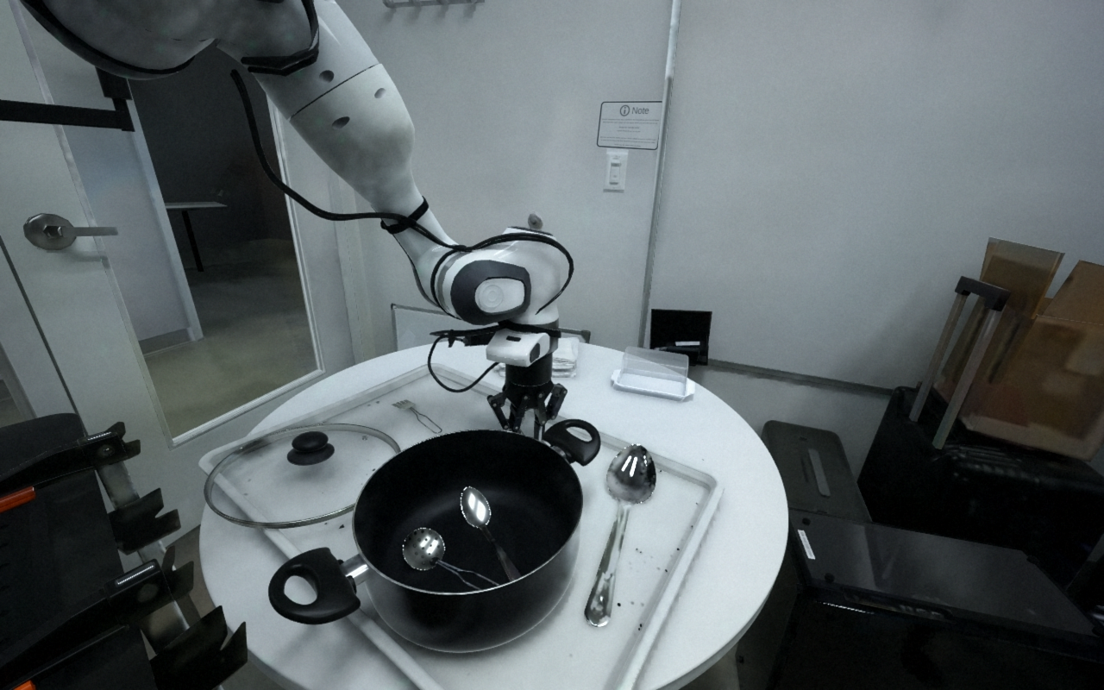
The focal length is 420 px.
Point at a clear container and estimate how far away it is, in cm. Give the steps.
Pixel: (662, 375)
Opposite edges: (621, 364), (687, 375)
Size in the image = √((687 - 621)² + (375 - 364)²) = 67 px
True size ≈ 13.6 cm
Depth = focal length × true size / size in the image = 420 × 13.6 / 67 = 85.3 cm
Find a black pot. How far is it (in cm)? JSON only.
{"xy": [423, 481], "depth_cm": 56.6}
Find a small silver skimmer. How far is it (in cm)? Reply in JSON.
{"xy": [421, 538], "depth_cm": 51.7}
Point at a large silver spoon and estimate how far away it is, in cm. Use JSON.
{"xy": [625, 486], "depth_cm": 63.6}
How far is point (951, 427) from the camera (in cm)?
100.9
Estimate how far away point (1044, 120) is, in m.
1.02
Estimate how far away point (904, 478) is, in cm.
108.8
